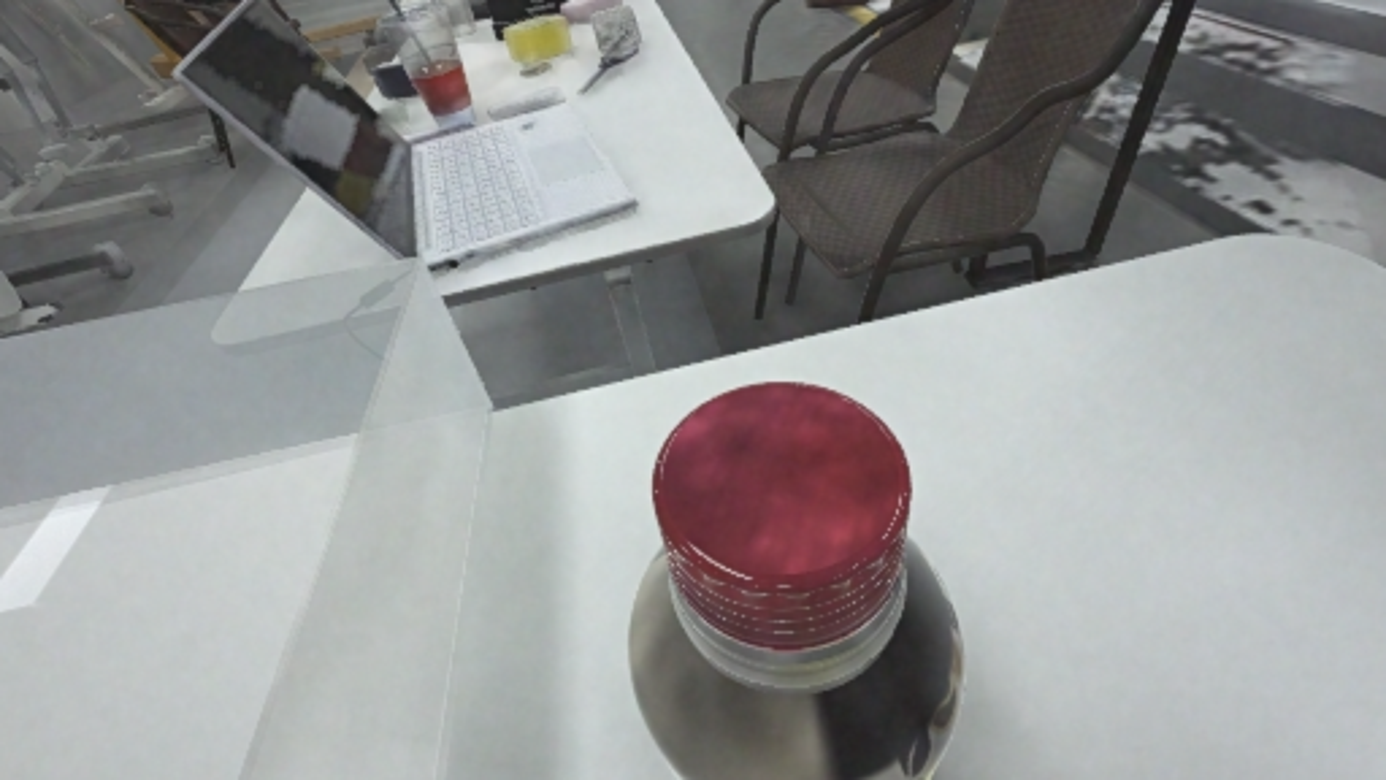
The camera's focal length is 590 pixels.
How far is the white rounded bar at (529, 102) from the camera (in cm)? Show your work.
True size ≈ 11.8 cm
Opposite edges: (490, 113), (565, 92)
Apparent size = √((565 - 490)² + (113 - 92)²) = 78 px
Depth = focal length × true size / apparent size = 590 × 11.8 / 78 = 89.3 cm
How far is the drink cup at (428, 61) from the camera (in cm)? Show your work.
True size ≈ 8.2 cm
Opposite edges: (403, 68), (460, 54)
Apparent size = √((460 - 403)² + (68 - 54)²) = 59 px
Depth = focal length × true size / apparent size = 590 × 8.2 / 59 = 82.0 cm
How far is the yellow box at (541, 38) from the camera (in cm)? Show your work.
True size ≈ 12.5 cm
Opposite edges: (506, 48), (570, 30)
Apparent size = √((570 - 506)² + (48 - 30)²) = 66 px
Depth = focal length × true size / apparent size = 590 × 12.5 / 66 = 111.7 cm
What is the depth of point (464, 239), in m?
0.628
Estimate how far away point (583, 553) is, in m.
0.232
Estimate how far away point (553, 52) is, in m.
1.112
